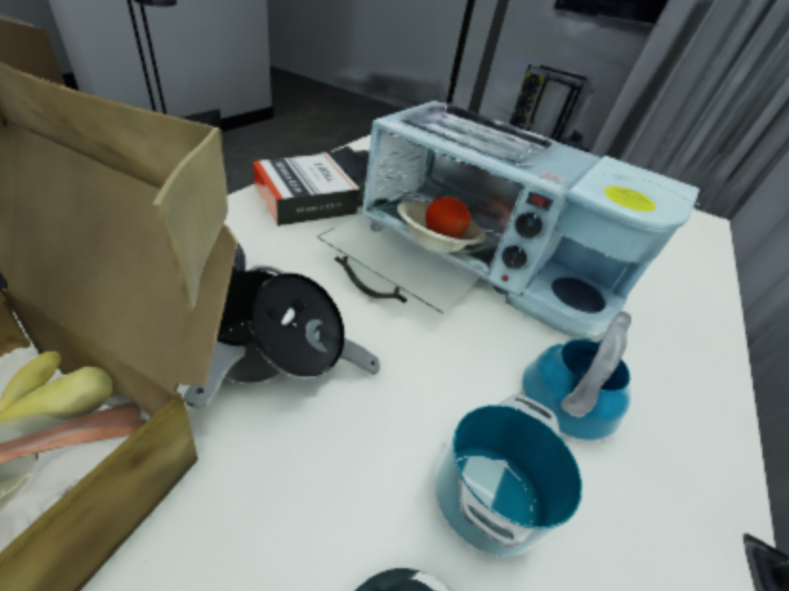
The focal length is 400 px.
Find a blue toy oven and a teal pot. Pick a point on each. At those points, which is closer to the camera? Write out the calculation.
Blue toy oven: at (569, 211), depth ≈ 50.9 cm
Teal pot: at (518, 496), depth ≈ 40.6 cm
Comparison: 40.6 < 50.9
Closer to the camera: teal pot
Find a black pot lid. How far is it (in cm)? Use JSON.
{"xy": [320, 327], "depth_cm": 46.9}
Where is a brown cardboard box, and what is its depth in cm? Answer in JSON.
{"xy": [128, 247], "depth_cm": 32.2}
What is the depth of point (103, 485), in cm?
28.4
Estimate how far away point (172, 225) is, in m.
0.18
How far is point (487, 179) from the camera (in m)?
0.73
